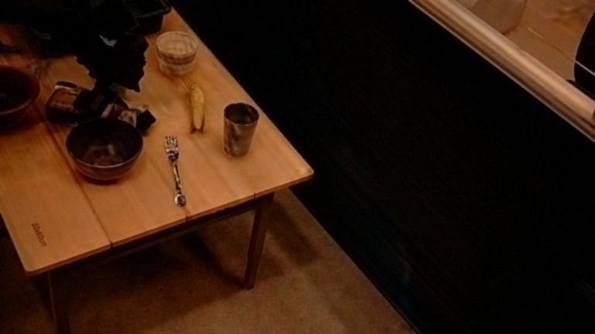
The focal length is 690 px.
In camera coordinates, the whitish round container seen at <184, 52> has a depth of 1.64 metres.
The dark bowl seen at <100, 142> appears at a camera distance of 1.38 metres.
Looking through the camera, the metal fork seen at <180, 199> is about 1.33 metres away.
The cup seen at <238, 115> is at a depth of 1.43 metres.
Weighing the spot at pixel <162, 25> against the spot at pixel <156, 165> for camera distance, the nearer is the spot at pixel <156, 165>.
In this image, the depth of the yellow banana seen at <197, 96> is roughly 1.52 metres.
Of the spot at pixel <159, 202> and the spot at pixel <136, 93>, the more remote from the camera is the spot at pixel <136, 93>.
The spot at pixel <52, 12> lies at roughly 1.15 metres from the camera.
